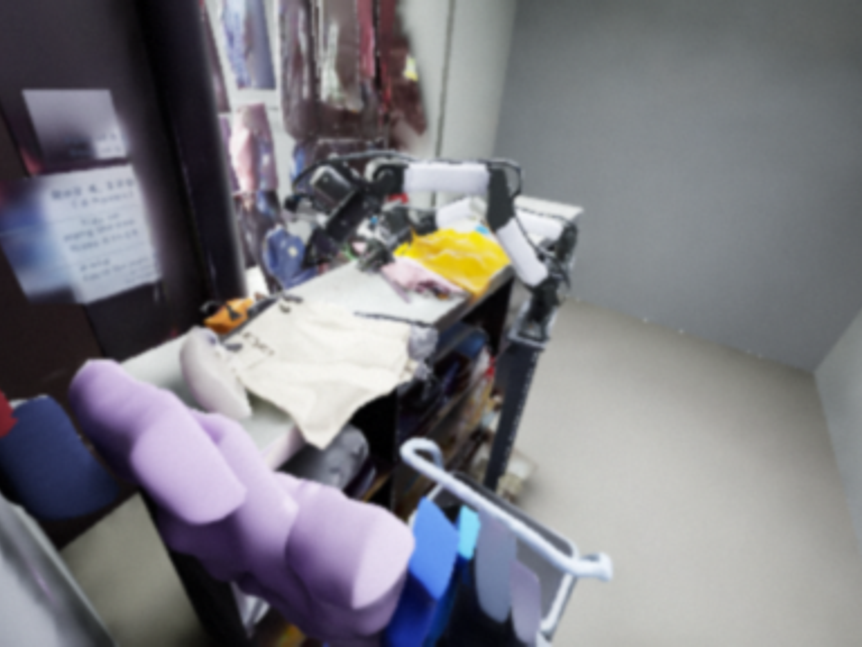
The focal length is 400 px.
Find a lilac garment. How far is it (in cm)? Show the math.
Pixel: (191, 459)
Opposite edges: (74, 414), (397, 602)
Apparent size = √((397 - 74)² + (602 - 414)²) = 374 px
Physical size ≈ 42.5 cm
Depth = focal length × physical size / apparent size = 400 × 42.5 / 374 = 45.5 cm
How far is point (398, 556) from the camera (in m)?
0.445
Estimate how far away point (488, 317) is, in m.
1.842
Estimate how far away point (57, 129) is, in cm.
71.3
